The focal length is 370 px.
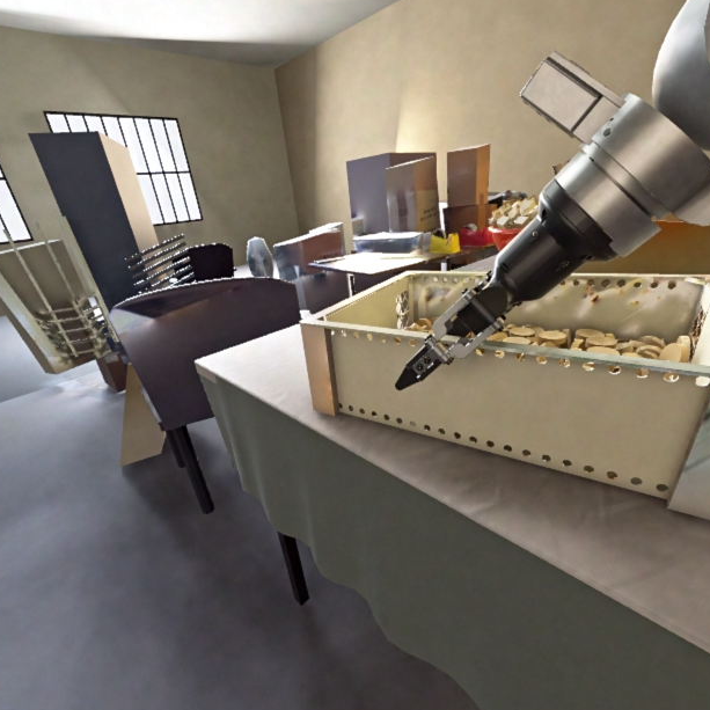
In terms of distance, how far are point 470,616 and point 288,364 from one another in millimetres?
487

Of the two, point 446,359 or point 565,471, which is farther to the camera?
point 565,471

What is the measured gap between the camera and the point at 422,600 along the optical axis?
42.6cm

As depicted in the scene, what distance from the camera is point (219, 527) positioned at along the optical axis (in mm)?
1343

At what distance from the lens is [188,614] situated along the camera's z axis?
41.07 inches

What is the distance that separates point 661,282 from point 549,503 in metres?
0.383

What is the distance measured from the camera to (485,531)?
0.324 metres

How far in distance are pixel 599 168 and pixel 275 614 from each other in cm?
121.8

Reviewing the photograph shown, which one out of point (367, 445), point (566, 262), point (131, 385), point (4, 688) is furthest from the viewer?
point (131, 385)

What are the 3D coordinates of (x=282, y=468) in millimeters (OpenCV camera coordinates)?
(-123, 192, 613)

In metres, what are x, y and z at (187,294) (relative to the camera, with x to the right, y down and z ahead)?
(-0.457, -0.159, 1.018)

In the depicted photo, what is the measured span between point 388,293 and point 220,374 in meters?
0.344

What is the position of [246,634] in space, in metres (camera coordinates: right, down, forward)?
(-0.299, 0.767, 0.974)

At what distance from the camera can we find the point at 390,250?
2.124m

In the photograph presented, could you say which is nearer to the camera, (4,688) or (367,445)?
(367,445)

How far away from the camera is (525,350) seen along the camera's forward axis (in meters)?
0.339

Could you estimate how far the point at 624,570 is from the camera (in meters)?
0.271

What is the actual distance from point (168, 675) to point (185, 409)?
70.0 cm

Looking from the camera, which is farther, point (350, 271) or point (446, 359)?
point (350, 271)

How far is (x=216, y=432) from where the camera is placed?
6.476ft

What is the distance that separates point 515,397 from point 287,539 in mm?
781

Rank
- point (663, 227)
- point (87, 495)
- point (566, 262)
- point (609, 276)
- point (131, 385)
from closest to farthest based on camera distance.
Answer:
point (566, 262) → point (609, 276) → point (663, 227) → point (131, 385) → point (87, 495)

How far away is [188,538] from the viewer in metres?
1.312
